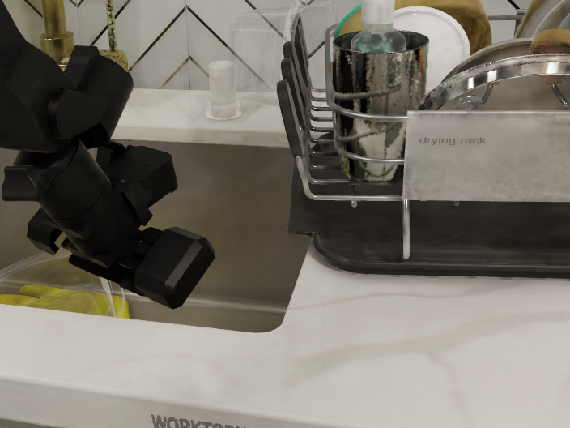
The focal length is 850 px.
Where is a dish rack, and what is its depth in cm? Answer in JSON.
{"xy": [431, 163], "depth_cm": 58.2}
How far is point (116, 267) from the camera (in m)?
0.782
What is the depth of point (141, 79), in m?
1.129
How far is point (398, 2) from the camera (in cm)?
69.4
